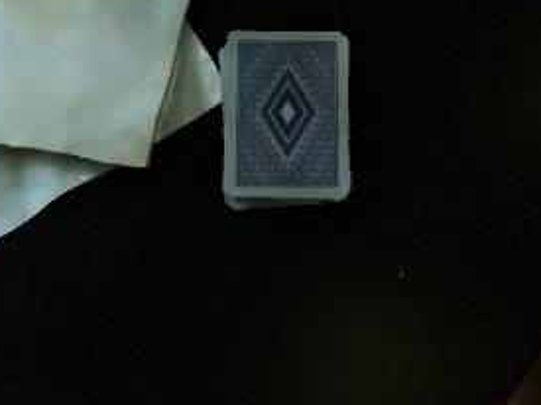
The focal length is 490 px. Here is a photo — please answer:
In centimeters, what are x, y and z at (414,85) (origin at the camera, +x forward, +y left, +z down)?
(26.3, -8.2, -6.7)

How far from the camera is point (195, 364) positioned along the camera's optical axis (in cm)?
26.3

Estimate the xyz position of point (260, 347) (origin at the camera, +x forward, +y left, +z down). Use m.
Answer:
(0.261, 0.003, 0.073)

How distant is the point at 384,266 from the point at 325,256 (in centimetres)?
3.2

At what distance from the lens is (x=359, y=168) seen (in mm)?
263

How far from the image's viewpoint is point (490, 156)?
257mm

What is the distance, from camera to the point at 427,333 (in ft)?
0.834

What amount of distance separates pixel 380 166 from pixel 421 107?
4.1 centimetres

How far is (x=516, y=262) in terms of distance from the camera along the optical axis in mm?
252

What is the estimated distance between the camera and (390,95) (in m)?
0.264

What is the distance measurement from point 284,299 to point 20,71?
181 mm

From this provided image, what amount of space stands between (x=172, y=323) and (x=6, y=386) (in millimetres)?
87

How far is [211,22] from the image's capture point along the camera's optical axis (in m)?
0.276

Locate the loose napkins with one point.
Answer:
(20,20)

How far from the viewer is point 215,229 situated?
0.877ft
